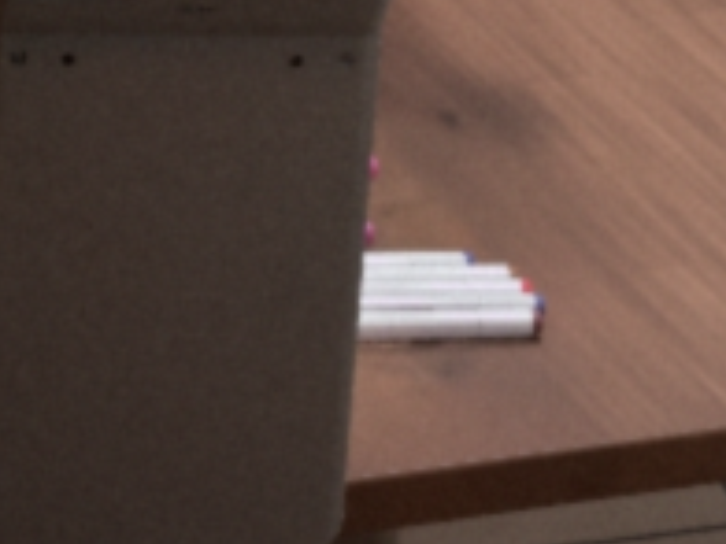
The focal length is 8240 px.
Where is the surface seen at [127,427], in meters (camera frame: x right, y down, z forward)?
(-0.110, 0.072, 3.838)

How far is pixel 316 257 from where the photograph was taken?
381.0cm

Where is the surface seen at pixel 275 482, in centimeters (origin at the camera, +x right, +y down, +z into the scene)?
(-4.1, 9.9, 386.2)

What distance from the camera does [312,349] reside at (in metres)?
3.83

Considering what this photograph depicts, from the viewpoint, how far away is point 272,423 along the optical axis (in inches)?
151.47

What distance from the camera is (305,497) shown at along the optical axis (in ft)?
12.69

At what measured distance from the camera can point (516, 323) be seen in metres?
4.50

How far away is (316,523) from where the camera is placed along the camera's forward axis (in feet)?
12.71

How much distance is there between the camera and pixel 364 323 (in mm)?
4482

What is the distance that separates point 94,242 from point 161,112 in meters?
0.07

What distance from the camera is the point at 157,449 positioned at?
3845 millimetres

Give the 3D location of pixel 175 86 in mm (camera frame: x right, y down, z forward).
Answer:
(-85, -85, 3761)

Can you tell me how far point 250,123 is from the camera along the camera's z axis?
377.5 centimetres
